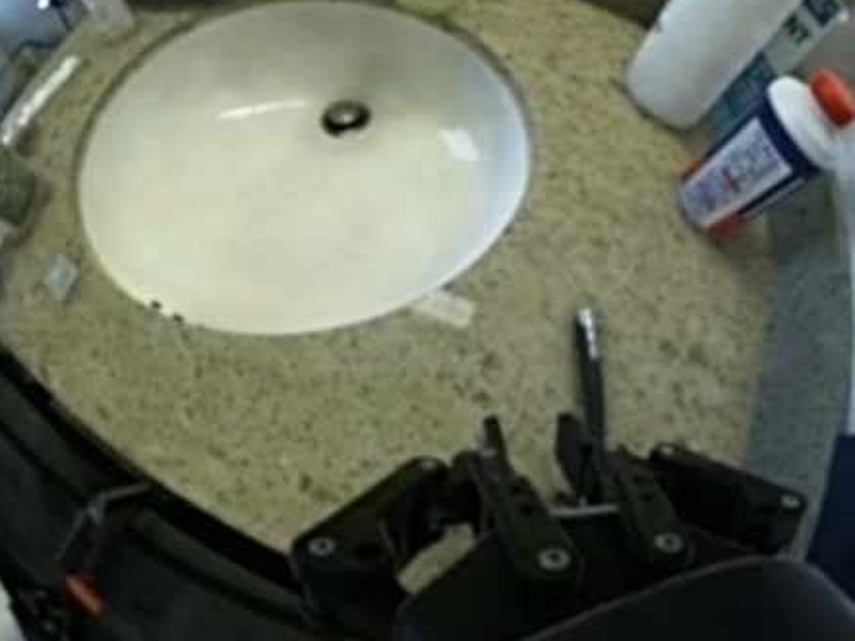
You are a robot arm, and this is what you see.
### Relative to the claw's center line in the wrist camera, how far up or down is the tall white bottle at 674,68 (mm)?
up by 234 mm

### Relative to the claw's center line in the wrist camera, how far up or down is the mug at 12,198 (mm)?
up by 148 mm

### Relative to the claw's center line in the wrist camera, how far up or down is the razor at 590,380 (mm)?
up by 11 mm

